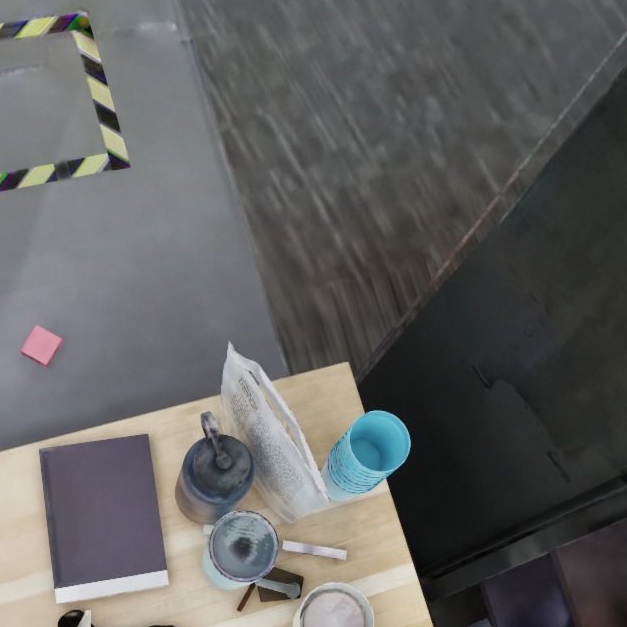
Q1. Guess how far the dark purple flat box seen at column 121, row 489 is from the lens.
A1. It's 1.46 m away.

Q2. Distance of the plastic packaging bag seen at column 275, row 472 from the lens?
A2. 1.39 m or so.

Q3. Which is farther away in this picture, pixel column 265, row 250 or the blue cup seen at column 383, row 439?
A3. Pixel column 265, row 250 is farther.

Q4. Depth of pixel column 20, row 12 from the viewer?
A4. The depth is 2.87 m.

